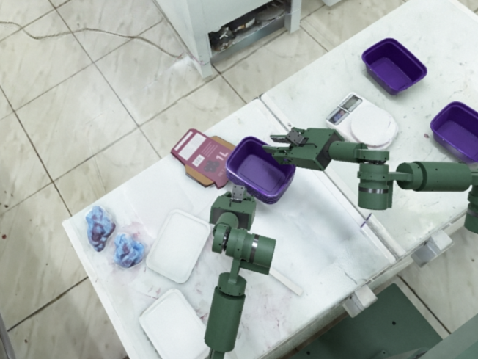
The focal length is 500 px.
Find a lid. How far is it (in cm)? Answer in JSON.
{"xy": [171, 338], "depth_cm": 126.8}
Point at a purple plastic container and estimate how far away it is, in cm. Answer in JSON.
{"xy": [399, 64], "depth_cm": 153.2}
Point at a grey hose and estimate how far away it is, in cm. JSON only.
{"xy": [9, 350], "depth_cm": 175.8}
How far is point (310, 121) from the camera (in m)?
1.51
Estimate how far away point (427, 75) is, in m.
1.51
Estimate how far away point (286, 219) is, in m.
1.38
